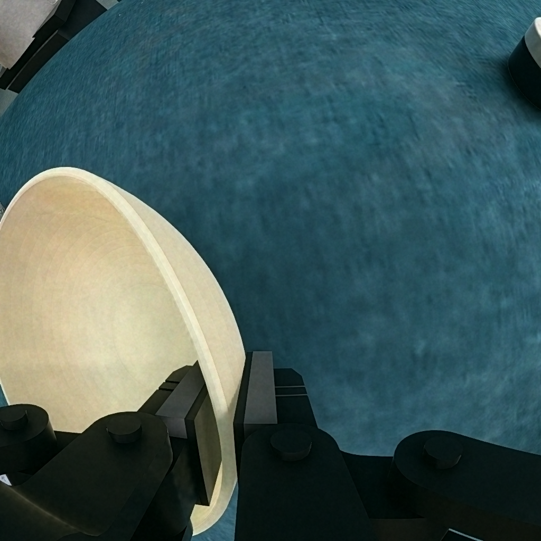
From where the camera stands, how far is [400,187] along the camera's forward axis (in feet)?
0.30

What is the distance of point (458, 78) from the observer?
0.08m

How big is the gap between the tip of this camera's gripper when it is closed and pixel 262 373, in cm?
1.7

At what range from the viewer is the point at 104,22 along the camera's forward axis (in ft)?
0.44

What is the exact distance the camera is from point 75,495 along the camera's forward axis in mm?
15

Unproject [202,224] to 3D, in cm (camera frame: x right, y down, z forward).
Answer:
(-2.9, -2.0, 11.2)

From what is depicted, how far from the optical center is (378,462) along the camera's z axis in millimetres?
29

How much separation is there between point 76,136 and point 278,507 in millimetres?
213

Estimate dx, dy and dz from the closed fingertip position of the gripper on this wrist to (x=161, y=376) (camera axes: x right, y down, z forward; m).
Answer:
(-0.040, 0.015, 0.041)

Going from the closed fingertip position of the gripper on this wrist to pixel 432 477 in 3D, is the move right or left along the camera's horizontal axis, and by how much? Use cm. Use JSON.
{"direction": "right", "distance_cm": 2.6}

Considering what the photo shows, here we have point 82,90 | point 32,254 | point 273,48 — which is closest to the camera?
point 32,254

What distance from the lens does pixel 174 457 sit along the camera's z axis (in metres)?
0.03

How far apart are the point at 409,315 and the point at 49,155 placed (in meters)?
0.26

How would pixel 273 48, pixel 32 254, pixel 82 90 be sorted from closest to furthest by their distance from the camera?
pixel 32 254, pixel 273 48, pixel 82 90

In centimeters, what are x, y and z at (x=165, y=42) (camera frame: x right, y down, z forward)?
(-6.6, -14.3, 11.6)

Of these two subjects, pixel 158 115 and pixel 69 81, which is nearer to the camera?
pixel 158 115

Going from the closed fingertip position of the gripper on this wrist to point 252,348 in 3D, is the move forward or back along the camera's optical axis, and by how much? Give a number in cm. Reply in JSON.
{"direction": "forward", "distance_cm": 4.3}

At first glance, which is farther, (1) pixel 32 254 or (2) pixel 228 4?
(2) pixel 228 4

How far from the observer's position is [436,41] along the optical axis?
8.0 cm

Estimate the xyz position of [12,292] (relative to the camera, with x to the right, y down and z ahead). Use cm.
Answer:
(-11.1, 0.9, 7.8)

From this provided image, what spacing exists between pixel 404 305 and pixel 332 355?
1.36 inches

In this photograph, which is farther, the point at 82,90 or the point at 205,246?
the point at 82,90

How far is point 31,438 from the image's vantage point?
0.067ft

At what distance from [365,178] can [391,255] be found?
3.1 cm

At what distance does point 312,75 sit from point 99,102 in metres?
0.14

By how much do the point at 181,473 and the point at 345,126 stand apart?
118 millimetres

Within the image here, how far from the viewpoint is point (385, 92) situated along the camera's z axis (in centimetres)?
9.0
